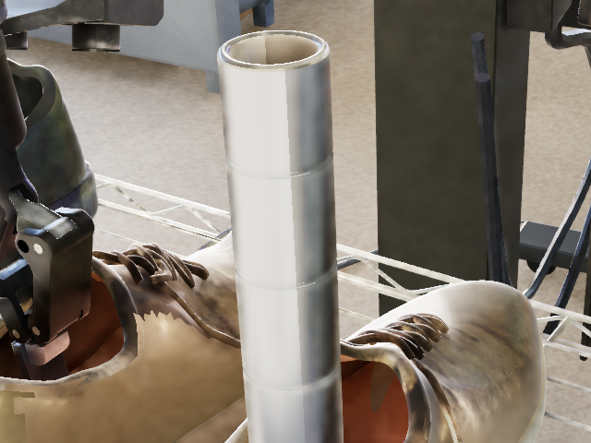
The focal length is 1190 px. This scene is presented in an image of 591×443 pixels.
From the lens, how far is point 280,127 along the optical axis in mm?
230

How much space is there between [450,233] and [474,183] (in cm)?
5.2

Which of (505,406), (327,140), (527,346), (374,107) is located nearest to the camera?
(327,140)

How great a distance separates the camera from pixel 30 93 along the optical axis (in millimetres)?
805

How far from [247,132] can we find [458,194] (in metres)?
0.689

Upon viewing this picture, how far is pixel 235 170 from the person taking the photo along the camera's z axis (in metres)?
0.239

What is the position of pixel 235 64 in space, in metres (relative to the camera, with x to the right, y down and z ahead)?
(-0.011, -0.030, 0.227)

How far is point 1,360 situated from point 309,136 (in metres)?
0.378

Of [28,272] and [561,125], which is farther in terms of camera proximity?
[561,125]

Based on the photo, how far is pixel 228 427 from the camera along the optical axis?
0.597 m

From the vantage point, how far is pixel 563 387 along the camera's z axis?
5.192ft

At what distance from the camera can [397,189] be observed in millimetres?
934

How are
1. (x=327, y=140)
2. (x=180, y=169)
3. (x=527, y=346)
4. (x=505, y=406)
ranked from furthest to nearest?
(x=180, y=169)
(x=527, y=346)
(x=505, y=406)
(x=327, y=140)

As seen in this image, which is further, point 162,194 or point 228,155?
point 162,194

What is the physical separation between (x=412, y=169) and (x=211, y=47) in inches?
62.57

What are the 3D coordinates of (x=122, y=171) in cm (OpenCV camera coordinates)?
(-32.4, -9.4, 223.8)

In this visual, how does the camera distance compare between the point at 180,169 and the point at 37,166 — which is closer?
the point at 37,166

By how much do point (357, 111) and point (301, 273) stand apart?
2.199m

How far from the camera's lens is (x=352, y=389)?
1.976 feet

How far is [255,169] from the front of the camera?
23.5 centimetres

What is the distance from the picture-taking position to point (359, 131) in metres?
2.340

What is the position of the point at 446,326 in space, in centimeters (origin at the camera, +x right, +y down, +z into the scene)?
(7.0, 4.8, 54.8)

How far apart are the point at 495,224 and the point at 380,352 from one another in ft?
0.974
